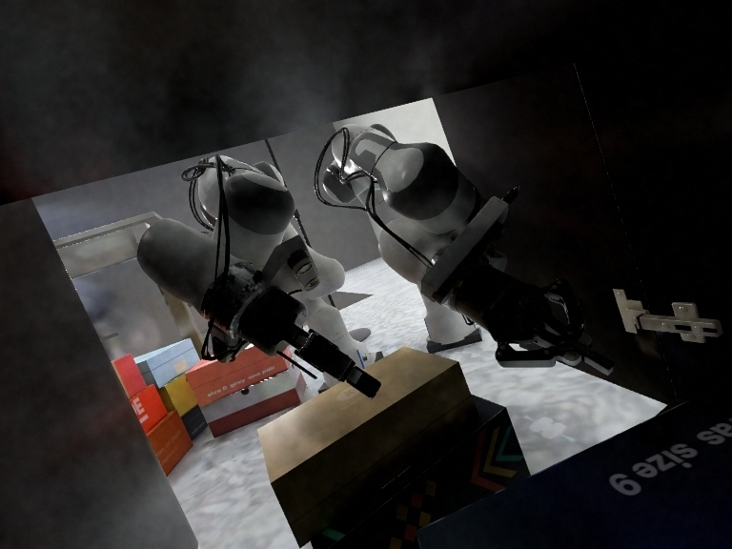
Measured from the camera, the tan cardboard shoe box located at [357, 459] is 402mm away.
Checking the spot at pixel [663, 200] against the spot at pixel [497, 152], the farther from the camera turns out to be the spot at pixel [497, 152].
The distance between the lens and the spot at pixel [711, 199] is 303mm.
